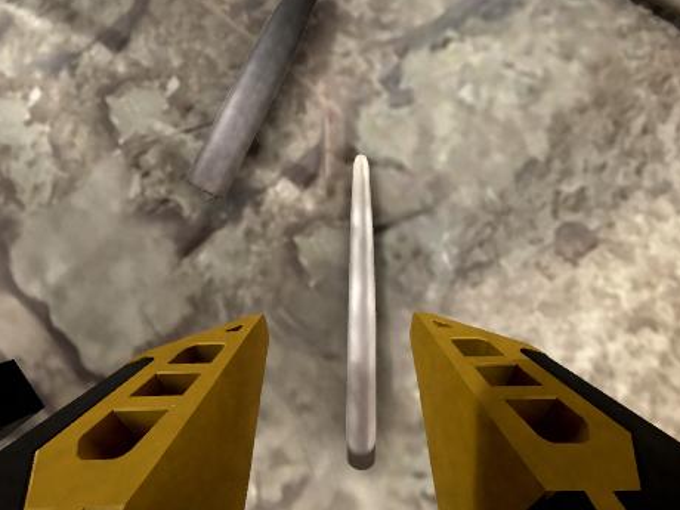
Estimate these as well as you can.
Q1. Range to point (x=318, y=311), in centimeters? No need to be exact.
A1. 15 cm

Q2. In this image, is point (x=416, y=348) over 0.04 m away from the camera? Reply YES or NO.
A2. YES

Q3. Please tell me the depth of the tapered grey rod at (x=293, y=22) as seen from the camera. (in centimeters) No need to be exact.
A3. 14 cm

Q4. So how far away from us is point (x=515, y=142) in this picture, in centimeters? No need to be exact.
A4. 15 cm

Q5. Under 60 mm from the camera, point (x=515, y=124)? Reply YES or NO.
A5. NO

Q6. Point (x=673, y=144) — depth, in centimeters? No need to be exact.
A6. 15 cm

